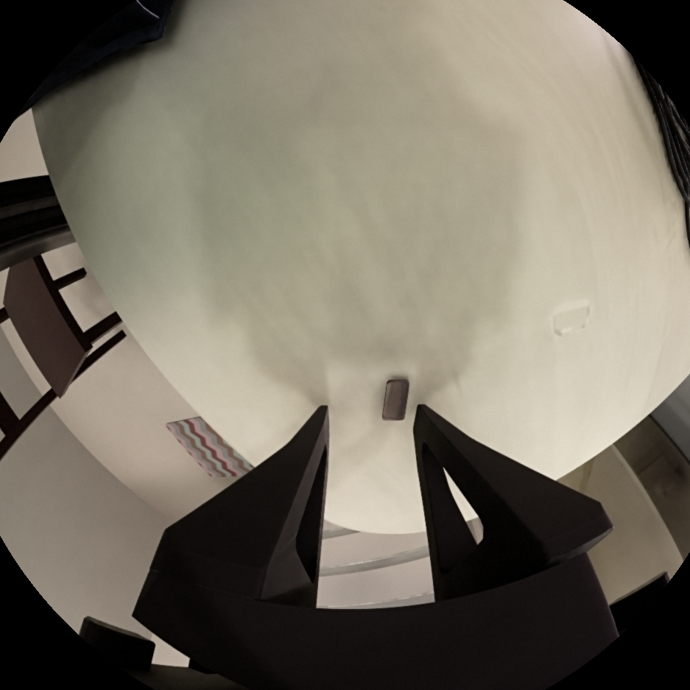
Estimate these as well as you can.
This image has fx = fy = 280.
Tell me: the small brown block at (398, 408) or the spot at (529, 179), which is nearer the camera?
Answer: spot at (529, 179)
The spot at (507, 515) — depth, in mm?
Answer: 37
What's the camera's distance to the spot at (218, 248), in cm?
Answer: 8.0
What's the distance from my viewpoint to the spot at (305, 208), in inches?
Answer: 2.9
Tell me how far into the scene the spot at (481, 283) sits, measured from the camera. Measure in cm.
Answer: 8.3
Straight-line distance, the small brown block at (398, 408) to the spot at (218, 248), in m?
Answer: 0.088
